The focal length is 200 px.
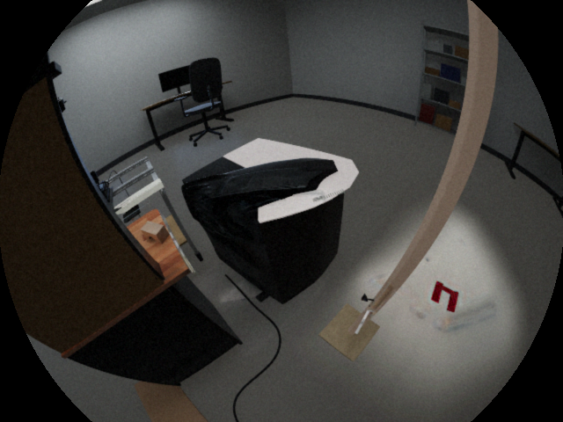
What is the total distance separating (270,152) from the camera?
0.732 meters

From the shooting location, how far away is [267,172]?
53.9cm

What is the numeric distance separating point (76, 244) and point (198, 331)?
0.376m

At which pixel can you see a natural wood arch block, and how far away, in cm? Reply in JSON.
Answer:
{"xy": [154, 229], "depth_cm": 34.7}

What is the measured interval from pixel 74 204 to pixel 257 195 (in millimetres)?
399

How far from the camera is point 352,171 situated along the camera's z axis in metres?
0.579

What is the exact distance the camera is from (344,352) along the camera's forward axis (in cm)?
56.4

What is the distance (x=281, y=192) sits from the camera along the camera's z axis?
19.80 inches

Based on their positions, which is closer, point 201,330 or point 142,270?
point 142,270

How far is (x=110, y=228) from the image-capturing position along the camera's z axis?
0.185 metres

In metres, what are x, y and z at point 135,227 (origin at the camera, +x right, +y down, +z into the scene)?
(-0.377, 0.042, 0.404)

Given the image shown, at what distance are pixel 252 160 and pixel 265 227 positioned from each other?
0.320m

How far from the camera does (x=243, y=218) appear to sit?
483 mm

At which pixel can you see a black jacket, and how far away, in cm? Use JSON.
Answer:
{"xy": [285, 179], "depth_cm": 51.4}

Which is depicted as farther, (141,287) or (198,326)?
(198,326)

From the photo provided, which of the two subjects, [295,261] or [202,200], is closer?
[202,200]

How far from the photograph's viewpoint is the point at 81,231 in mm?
153

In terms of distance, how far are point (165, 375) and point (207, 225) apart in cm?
56.0

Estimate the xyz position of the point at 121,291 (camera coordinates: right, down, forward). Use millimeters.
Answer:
(-259, 131, 224)
